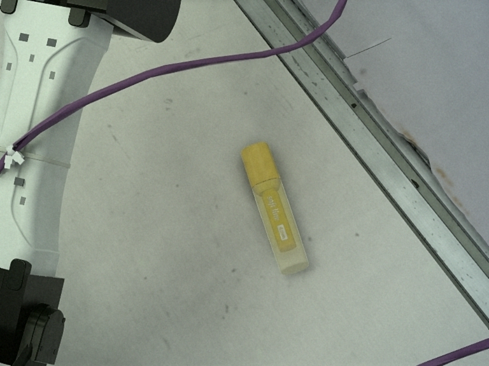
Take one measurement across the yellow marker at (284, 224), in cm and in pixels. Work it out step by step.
Real span: about 2.5 cm
Edge pixels: (266, 231), (295, 221)
Span in the image = sqrt((295 - 266)^2 + (231 - 221)^2) = 31 px
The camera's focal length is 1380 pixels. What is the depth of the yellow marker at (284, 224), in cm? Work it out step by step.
Distance from the camera = focal length * real span / span in the image = 1380 * 2.5 / 31 = 111.3 cm
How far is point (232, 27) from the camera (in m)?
1.229
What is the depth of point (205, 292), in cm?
110.5
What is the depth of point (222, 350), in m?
1.077
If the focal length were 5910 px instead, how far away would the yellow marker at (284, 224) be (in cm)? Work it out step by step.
Distance from the camera = focal length * real span / span in the image = 5910 * 2.5 / 31 = 476.6 cm
